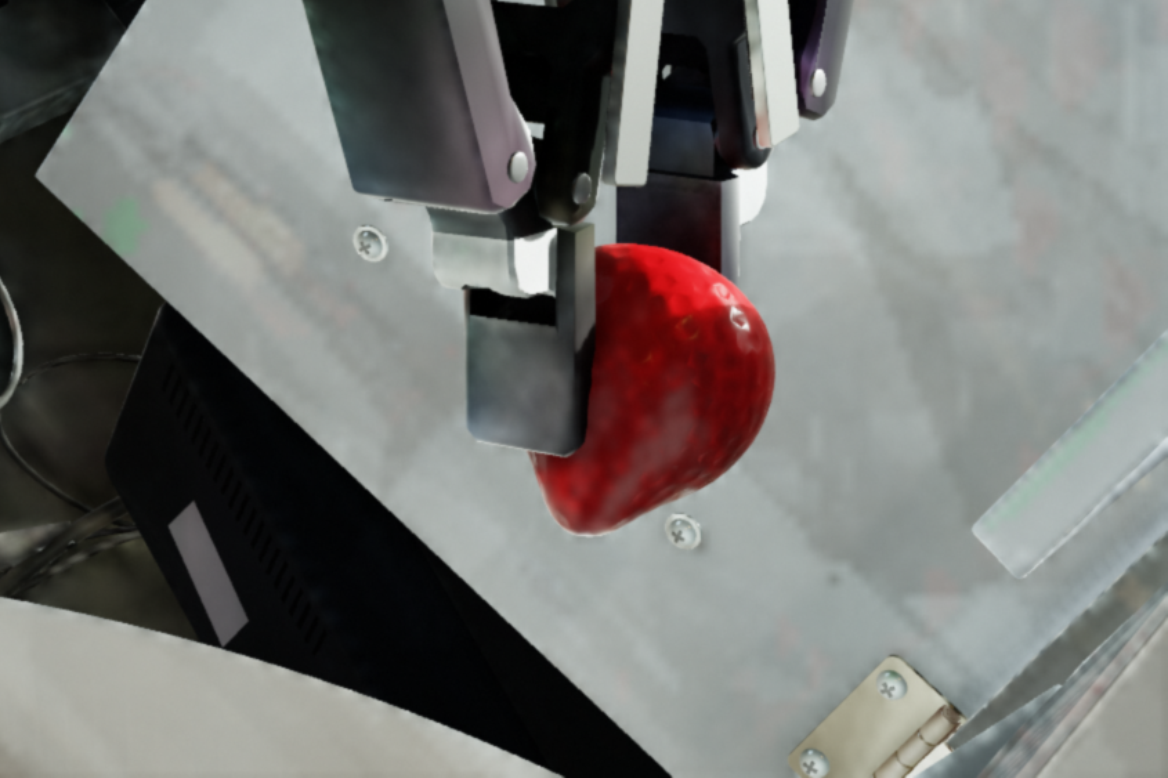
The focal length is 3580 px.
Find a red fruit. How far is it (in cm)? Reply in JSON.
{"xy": [712, 373], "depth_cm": 57.0}
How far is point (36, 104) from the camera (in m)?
2.090
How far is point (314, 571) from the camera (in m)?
1.698
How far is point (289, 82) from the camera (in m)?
0.818
